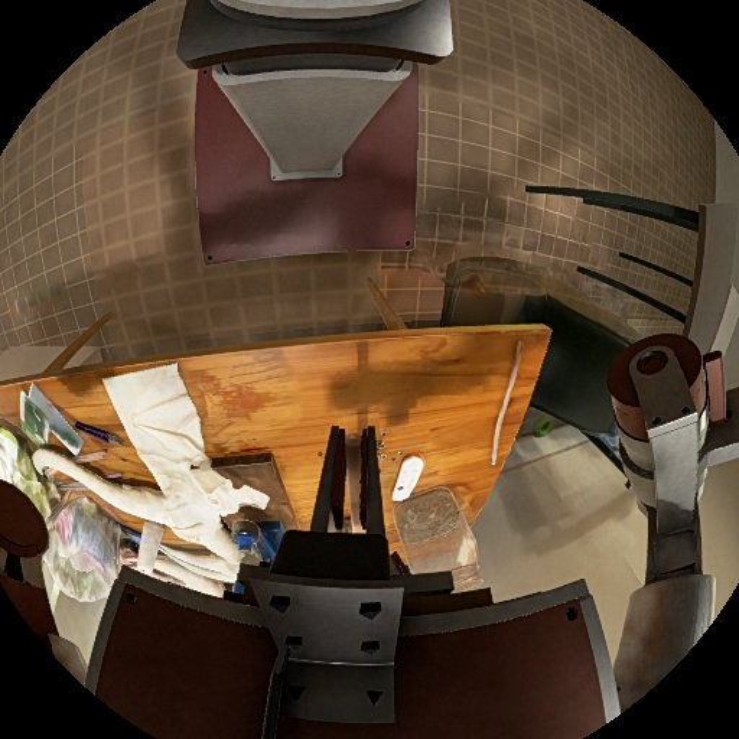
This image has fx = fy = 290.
Which one is less deep in the scene, the white thread cone near x=149, y=528 or the green packet near x=44, y=429?
A) the white thread cone B) the green packet
-> B) the green packet
Which one is less deep in the scene, point x=280, y=589 or point x=409, y=475?
A) point x=280, y=589 B) point x=409, y=475
-> A) point x=280, y=589
Which one is less deep in the scene, point x=210, y=461 or point x=345, y=42?
A) point x=345, y=42 B) point x=210, y=461
-> A) point x=345, y=42
Which one is less deep in the scene, point x=276, y=214 or point x=638, y=414?
A) point x=276, y=214 B) point x=638, y=414
-> B) point x=638, y=414
Estimate depth: point x=319, y=189.
A) 634mm B) 320mm
-> A) 634mm
How far is it from the green packet near x=44, y=429 over to the white thread cone near x=149, y=528?
A) 300mm B) 204mm
-> A) 300mm
Checking: how far is point x=319, y=189 from point x=409, y=475?
A) 678mm B) 1119mm
-> A) 678mm
